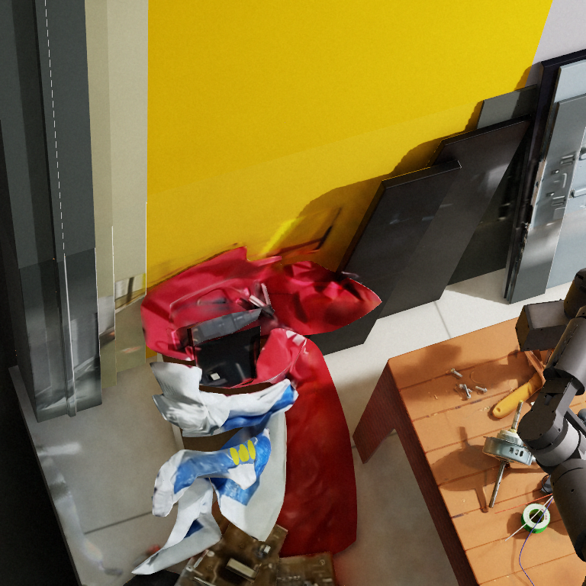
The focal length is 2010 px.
Q1. What's the z-distance of the surface at column 275, row 165 from the camera? Reply in plain English.
A1. Around 3.15 m.

Q2. does the camera sit more than 2.2 m from the surface at column 188, row 145
A2. Yes.

Q3. Between the silver motor component located at column 509, row 448 and the surface at column 523, row 517, what's the distance? Reply in plain English.
A3. 0.11 m

